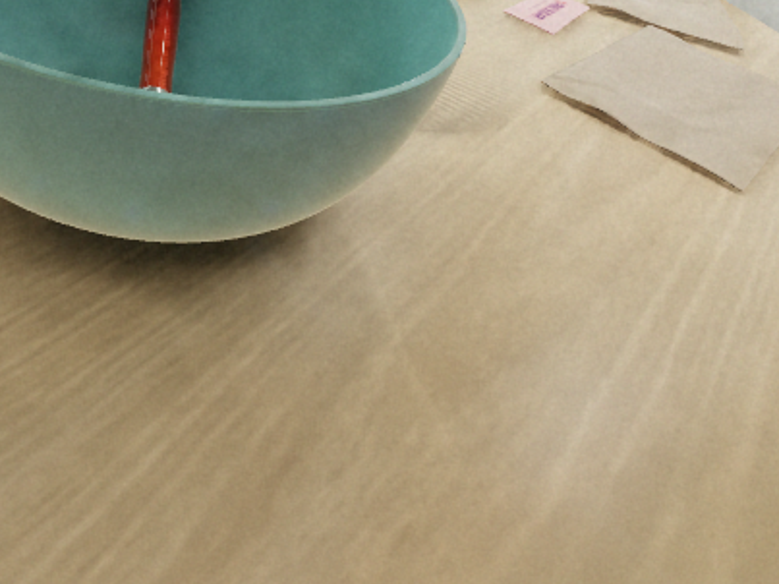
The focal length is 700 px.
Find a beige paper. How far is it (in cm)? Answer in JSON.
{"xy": [677, 99], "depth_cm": 37.6}
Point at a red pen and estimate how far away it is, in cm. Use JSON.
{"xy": [163, 16], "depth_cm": 24.9}
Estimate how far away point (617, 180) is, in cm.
29.9
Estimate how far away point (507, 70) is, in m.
0.365
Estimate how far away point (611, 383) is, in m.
0.205
